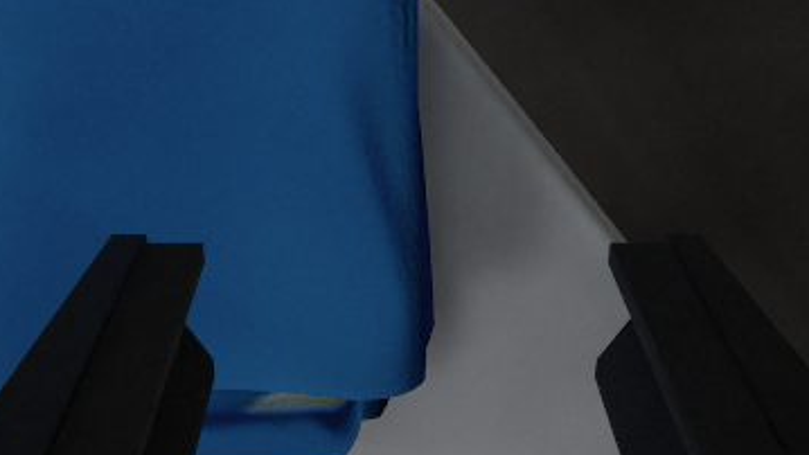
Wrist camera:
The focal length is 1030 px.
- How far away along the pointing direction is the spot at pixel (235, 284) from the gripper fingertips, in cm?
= 9.2
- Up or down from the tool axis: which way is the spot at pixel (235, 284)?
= down
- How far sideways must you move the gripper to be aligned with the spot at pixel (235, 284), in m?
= 0.038 left
